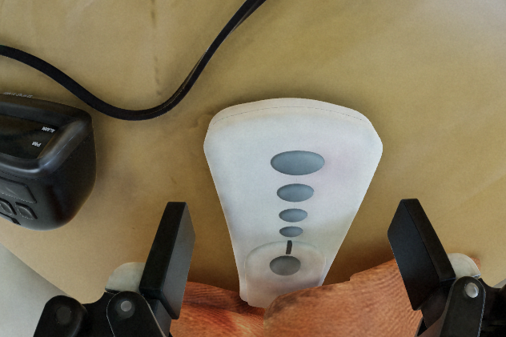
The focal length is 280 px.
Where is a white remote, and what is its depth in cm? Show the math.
Pixel: (281, 218)
Opposite edges: (224, 213), (372, 176)
Apparent size = √((372 - 224)² + (213 - 176)²) = 153 px
Real size ≈ 5.4 cm
Depth = focal length · real size / apparent size = 280 · 5.4 / 153 = 9.9 cm
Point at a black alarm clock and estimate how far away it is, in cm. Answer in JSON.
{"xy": [28, 154], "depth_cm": 8.5}
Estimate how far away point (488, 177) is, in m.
0.13
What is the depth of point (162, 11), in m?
0.09
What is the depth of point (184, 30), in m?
0.10
